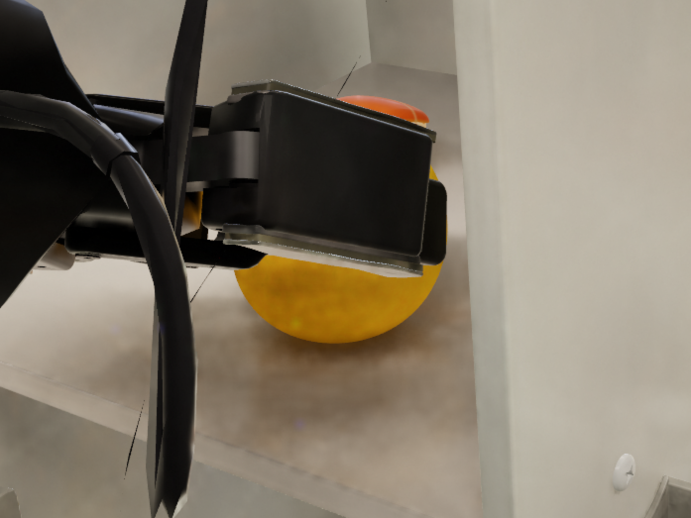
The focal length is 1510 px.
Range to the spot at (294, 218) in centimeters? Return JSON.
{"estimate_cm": 28.7}
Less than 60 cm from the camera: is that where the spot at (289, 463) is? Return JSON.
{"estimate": true}
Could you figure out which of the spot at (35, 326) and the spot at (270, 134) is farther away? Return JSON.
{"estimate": "spot at (35, 326)"}
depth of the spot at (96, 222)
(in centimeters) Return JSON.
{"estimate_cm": 31.3}
